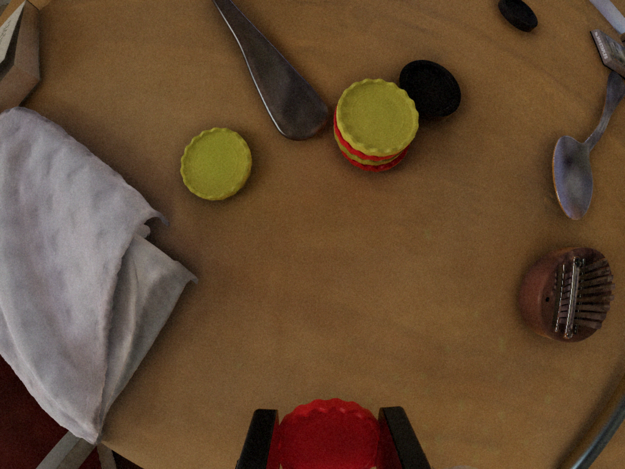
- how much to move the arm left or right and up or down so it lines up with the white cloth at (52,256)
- Left: 123 mm, up: 50 mm.
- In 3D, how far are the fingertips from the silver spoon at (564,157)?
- Around 181 mm.
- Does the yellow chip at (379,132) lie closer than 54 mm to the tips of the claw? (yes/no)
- No.
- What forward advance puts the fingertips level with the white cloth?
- Around 24 mm.
